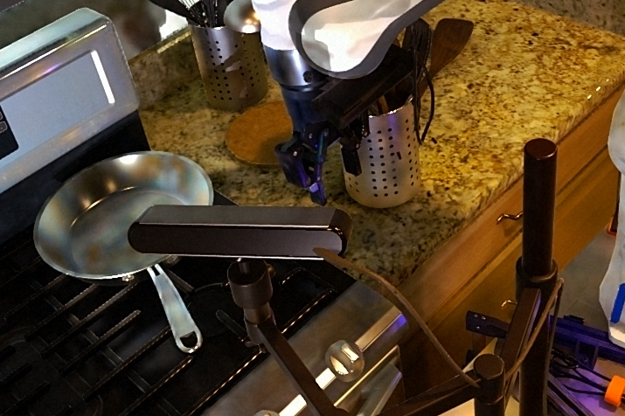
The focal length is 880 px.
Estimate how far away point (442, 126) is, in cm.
147.3
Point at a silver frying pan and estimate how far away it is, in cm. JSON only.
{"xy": [93, 218], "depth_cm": 137.1}
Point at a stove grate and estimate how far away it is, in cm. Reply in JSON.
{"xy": [121, 366], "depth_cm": 113.3}
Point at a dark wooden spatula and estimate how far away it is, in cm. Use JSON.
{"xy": [454, 30], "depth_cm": 166.7}
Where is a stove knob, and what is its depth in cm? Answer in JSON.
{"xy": [342, 355], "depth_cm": 109.0}
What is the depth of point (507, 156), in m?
1.39
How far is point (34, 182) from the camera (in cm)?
136.3
